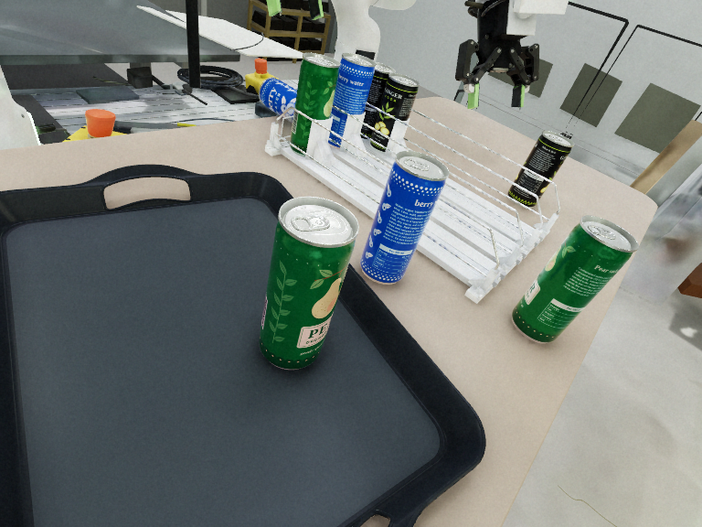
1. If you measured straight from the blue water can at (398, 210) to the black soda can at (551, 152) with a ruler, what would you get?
0.376 m
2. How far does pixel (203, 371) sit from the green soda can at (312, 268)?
0.128 m
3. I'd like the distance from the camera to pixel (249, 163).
0.551 m
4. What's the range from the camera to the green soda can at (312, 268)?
0.238 m
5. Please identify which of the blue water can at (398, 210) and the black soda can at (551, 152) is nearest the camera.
The blue water can
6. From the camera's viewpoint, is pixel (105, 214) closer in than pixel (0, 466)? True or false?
False
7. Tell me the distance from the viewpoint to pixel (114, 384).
0.268 m
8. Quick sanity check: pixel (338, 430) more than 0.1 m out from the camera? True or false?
True
